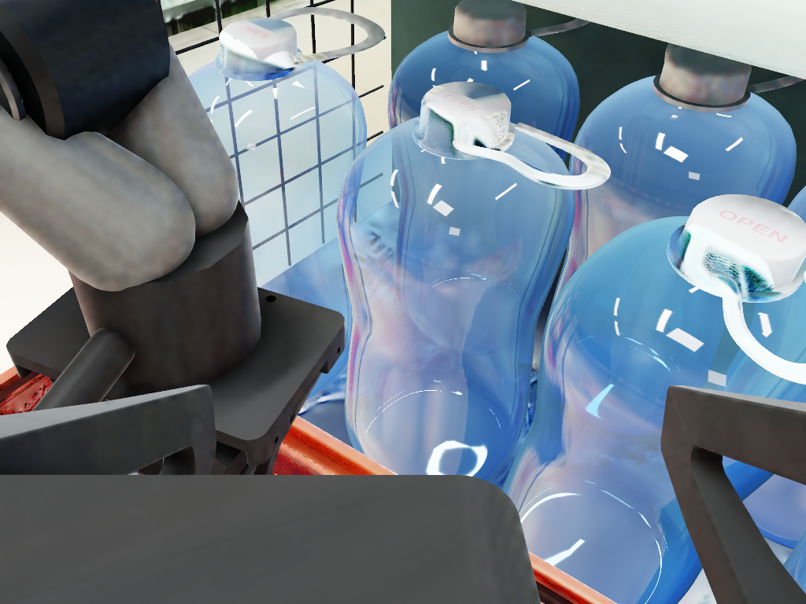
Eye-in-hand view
The estimated depth of the water jug at pixel (458,297) from the camera is 38.7 cm.
Laterally, the water jug at pixel (458,297) lies away from the gripper tips by 2.2 cm to the right.
The left-right offset of the surface at (674,99) with respect to the end effector is 15.1 cm to the right.
From the fingertips, the distance to the surface at (9,197) comes to 12.6 cm.
The side-to-side move that centers the gripper on the surface at (147,132) is 8.2 cm to the left.
The forward distance from the fingertips along the gripper's axis to the surface at (674,99) is 31.3 cm.
